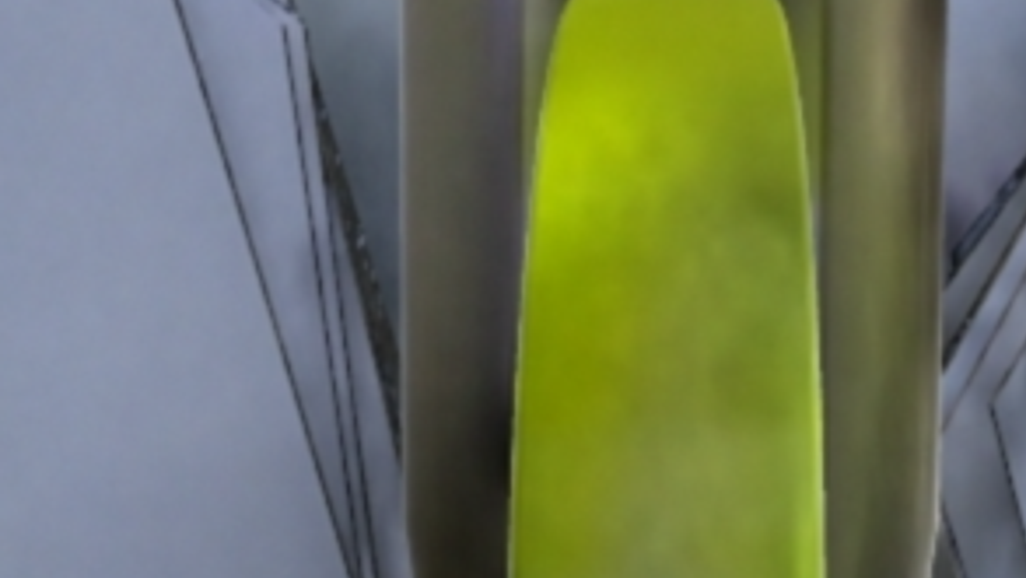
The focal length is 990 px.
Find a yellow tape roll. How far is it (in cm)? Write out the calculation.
Pixel: (695, 562)
Opposite edges: (507, 546), (822, 546)
Size in pixels = 822 - 507 = 315 px
True size ≈ 2.1 cm
Depth = focal length × true size / size in pixels = 990 × 2.1 / 315 = 6.6 cm
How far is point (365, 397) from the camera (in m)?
0.170
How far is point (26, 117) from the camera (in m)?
0.159
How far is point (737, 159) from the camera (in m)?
0.076
